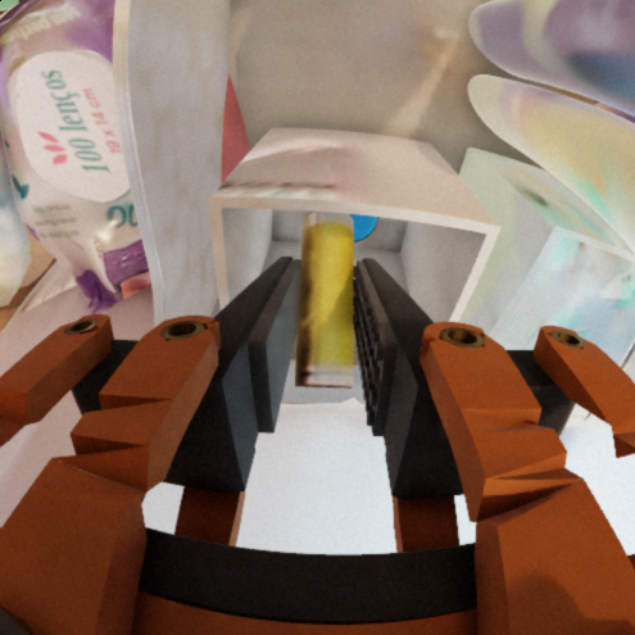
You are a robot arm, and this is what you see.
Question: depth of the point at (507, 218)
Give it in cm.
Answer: 10.2 centimetres.

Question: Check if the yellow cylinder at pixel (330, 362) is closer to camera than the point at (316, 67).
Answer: Yep.

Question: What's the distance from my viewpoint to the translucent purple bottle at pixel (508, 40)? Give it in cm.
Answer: 6.7 centimetres.

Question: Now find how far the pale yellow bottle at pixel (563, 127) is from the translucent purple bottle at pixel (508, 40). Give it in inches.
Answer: 2.0 inches.

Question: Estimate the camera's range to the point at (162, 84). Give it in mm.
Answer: 69 millimetres.

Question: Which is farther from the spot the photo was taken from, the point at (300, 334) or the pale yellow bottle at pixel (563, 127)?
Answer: The point at (300, 334).

